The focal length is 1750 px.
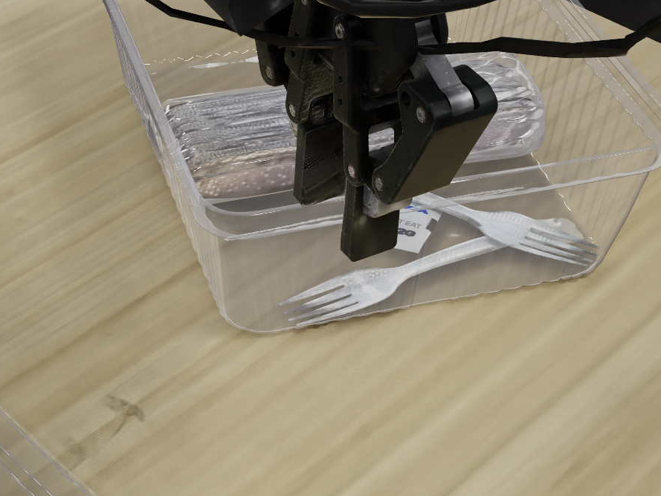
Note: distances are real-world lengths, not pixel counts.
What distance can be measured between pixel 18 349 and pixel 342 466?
0.17 meters

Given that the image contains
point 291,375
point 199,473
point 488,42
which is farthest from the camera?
point 291,375

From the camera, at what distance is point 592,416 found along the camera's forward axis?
0.80 metres

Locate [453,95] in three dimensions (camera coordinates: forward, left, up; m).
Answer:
(0.590, -0.042, 0.052)

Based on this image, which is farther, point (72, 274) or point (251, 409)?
point (72, 274)

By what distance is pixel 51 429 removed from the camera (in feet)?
2.55

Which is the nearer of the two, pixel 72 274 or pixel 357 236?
pixel 357 236

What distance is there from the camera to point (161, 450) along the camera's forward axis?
771 millimetres

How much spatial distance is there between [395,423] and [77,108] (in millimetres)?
295

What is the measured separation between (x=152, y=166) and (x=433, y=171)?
1.122ft

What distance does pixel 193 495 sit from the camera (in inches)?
29.57

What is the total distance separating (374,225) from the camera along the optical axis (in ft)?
2.20

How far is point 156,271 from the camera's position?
0.87m

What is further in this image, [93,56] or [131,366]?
[93,56]

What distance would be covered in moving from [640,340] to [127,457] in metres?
0.25

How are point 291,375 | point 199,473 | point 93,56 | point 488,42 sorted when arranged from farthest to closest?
point 93,56 > point 291,375 > point 199,473 > point 488,42

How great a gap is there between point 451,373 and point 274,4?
13.62 inches

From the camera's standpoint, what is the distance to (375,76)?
615mm

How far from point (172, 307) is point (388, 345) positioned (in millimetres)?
106

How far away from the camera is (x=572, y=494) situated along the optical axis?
0.76m

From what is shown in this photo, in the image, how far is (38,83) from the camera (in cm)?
99.1

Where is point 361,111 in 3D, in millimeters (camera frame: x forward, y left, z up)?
(627, -11, 49)

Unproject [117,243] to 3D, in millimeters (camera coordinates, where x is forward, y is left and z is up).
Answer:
(882, 108, 2)
